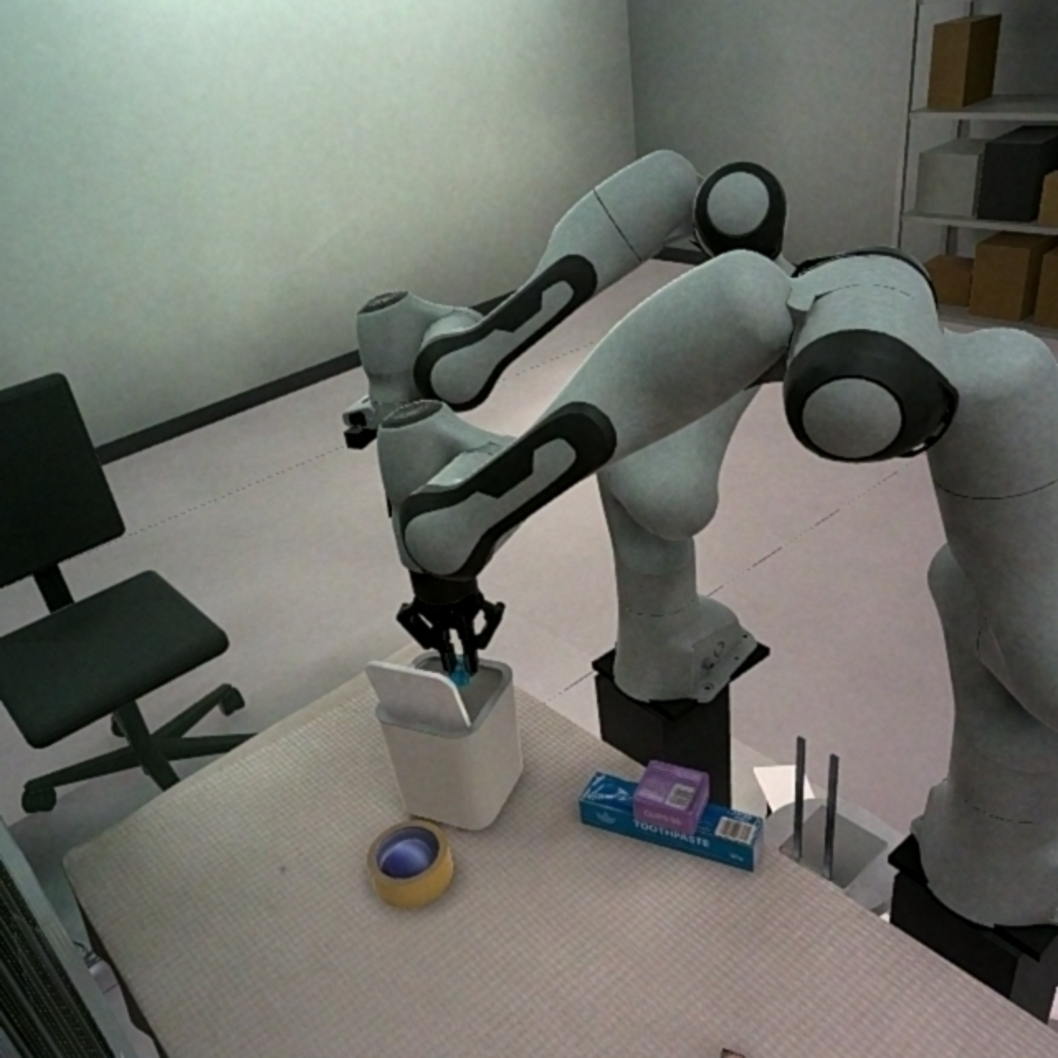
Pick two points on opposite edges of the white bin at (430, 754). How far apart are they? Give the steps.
True span ≈ 16.8 cm
Edge pixels: (387, 748), (518, 732)
Apparent span = √((518 − 387)² + (748 − 732)²) = 132 px
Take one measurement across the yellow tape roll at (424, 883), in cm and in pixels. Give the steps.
True span ≈ 10.1 cm
Edge pixels: (399, 823), (420, 905)
Apparent span = √((420 − 399)² + (905 − 823)²) = 85 px
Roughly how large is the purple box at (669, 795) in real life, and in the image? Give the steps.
True span ≈ 8.2 cm
Edge pixels: (636, 786), (705, 806)
Apparent span = √((705 − 636)² + (806 − 786)²) = 72 px
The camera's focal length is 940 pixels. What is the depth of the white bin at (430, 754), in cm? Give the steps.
Distance = focal length × true span / apparent span = 940 × 16.8 / 132 = 119.6 cm
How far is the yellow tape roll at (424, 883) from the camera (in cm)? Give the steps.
Distance = focal length × true span / apparent span = 940 × 10.1 / 85 = 111.7 cm
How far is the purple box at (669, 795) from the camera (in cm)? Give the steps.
Distance = focal length × true span / apparent span = 940 × 8.2 / 72 = 107.1 cm
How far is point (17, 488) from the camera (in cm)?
210.9
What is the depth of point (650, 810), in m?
1.075
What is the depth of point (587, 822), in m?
1.149
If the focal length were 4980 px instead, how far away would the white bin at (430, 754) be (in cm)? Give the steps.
Distance = focal length × true span / apparent span = 4980 × 16.8 / 132 = 633.8 cm
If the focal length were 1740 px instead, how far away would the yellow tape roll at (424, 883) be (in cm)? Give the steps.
Distance = focal length × true span / apparent span = 1740 × 10.1 / 85 = 206.8 cm
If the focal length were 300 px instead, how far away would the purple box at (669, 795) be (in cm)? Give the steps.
Distance = focal length × true span / apparent span = 300 × 8.2 / 72 = 34.2 cm
